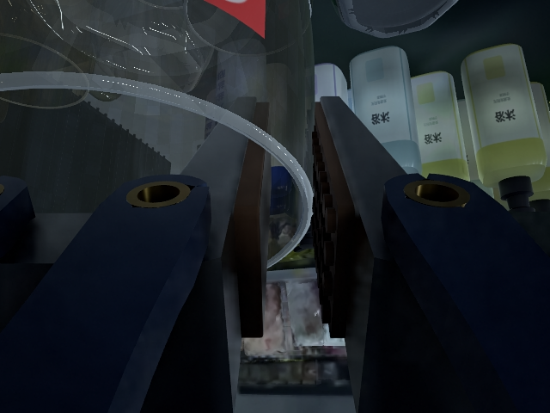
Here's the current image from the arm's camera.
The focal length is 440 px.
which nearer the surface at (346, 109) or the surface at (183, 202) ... surface at (183, 202)
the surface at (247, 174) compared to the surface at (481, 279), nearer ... surface at (481, 279)
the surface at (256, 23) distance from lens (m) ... 0.070
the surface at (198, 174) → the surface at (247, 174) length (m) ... 0.007
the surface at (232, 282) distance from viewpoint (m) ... 0.050
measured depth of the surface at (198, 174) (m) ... 0.059
